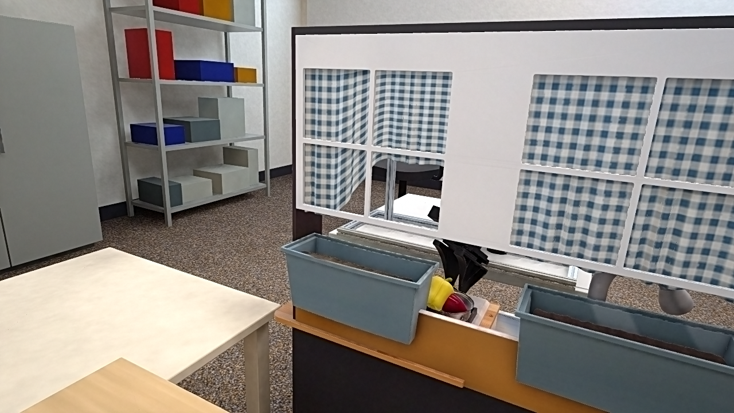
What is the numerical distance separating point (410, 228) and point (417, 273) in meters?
0.10

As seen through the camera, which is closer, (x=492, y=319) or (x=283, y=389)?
(x=492, y=319)

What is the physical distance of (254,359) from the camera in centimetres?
93.3

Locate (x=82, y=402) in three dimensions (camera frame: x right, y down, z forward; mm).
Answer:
(-338, 232, 501)

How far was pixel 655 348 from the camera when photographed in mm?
487

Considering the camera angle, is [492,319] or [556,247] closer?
[556,247]

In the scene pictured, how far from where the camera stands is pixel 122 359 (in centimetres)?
58.0

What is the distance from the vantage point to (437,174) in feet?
8.85

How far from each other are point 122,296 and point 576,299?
91.4 cm

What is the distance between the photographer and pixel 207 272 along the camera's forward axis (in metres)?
2.20

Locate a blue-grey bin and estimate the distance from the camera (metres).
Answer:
[335,295], 0.707 metres

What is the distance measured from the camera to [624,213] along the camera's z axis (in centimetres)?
52.9

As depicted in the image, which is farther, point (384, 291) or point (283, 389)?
point (283, 389)

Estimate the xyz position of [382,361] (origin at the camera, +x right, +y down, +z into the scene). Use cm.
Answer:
(2.7, 27.0, 73.8)

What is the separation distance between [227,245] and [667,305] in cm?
234.6

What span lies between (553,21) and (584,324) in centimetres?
38.1

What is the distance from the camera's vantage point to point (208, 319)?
0.87 m

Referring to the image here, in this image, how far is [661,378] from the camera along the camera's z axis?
498mm
